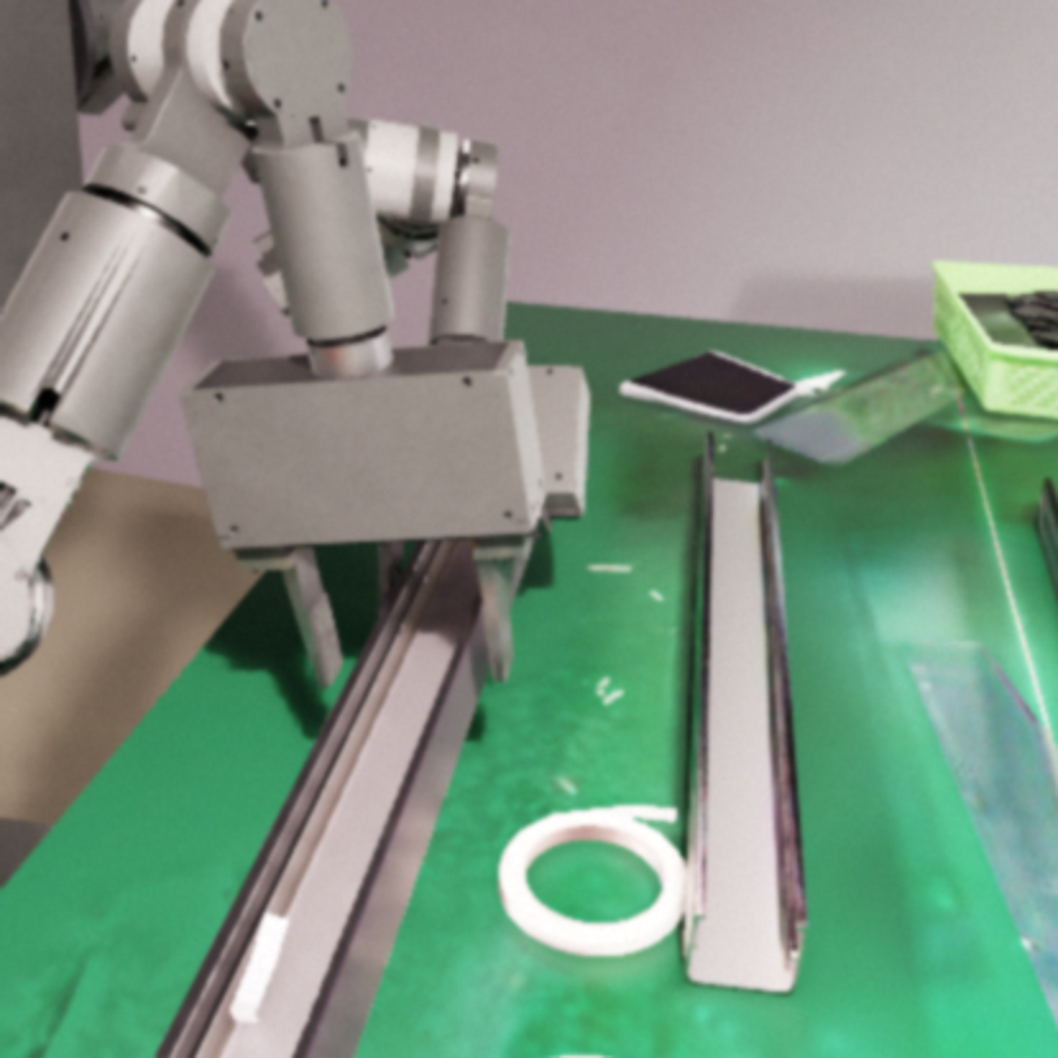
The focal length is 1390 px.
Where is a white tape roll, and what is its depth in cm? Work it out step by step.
Pixel: (594, 944)
Edge pixels: (498, 880), (687, 880)
Apparent size = 687 - 498 = 189 px
Actual size ≈ 10.3 cm
Distance from the camera = focal length × actual size / apparent size = 1390 × 10.3 / 189 = 75.8 cm
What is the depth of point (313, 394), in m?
0.641
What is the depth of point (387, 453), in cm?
65.1
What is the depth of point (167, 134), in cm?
59.0
